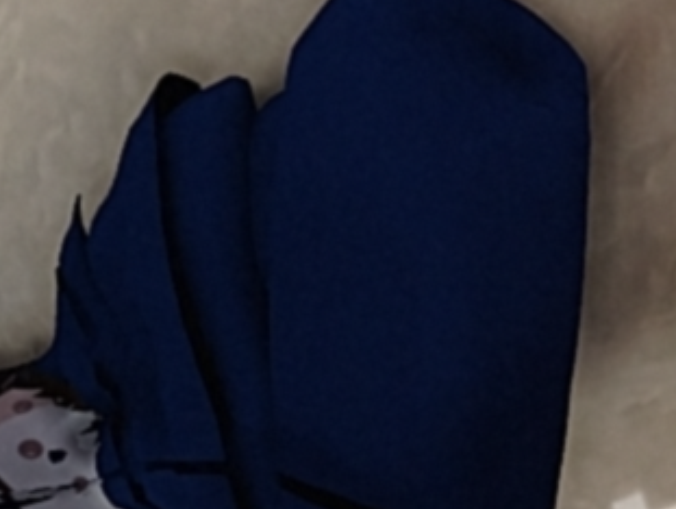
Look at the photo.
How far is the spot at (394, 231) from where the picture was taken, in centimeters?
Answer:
Its depth is about 8.8 centimetres.
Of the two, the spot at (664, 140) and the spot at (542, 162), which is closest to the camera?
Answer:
The spot at (542, 162) is the nearer one.
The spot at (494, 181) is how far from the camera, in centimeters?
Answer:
Maybe 8.6 centimetres.
